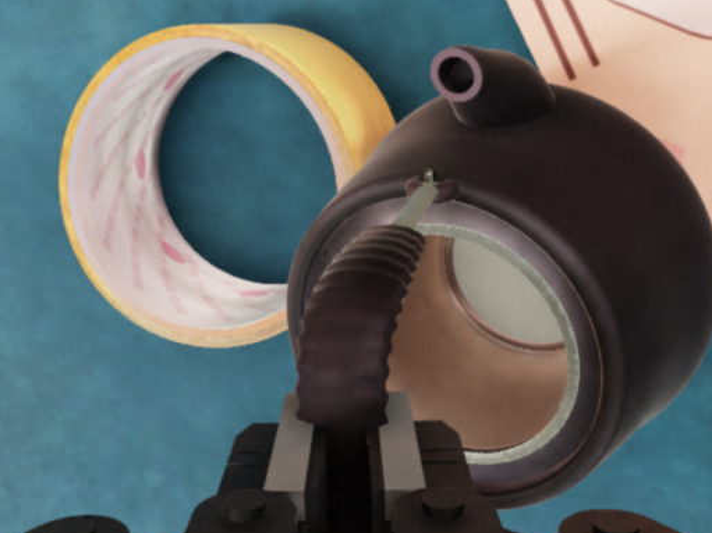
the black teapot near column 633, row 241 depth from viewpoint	20.3 cm
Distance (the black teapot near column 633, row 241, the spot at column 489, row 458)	5.8 cm
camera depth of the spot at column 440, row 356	25.6 cm
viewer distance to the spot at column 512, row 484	22.2 cm
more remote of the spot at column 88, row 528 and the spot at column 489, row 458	The spot at column 489, row 458
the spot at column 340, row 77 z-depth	28.4 cm
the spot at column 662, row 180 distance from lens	21.7 cm
